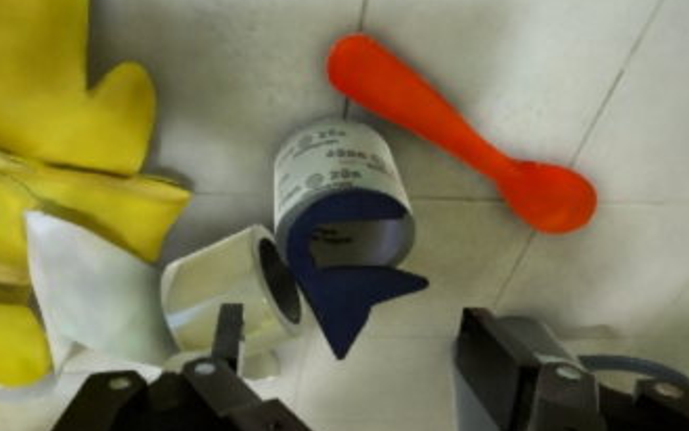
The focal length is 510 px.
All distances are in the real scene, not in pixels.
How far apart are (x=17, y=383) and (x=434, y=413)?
293 millimetres

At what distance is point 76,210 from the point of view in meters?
0.19

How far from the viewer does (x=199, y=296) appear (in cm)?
21.6

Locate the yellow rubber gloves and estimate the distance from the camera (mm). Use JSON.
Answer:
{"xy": [17, 82], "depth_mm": 152}

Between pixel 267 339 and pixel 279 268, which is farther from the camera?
pixel 279 268

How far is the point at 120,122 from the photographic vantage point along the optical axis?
0.17 m

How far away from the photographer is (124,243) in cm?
21.0

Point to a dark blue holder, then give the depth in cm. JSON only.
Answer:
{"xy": [344, 180], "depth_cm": 18.5}

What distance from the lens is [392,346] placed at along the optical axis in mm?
332

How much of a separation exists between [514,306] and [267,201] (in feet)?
0.55

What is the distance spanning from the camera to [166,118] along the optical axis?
21.0 centimetres

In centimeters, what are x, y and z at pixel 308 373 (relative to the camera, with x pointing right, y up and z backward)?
(-2.7, -10.9, -34.0)

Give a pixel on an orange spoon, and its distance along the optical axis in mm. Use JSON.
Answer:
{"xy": [378, 74], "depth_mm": 207}

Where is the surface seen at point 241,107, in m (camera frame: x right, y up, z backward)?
(-0.045, 0.044, -0.213)

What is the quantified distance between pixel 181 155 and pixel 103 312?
0.08 m

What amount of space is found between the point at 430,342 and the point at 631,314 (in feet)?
0.40

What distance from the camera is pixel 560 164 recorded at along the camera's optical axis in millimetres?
258

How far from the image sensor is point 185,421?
105mm
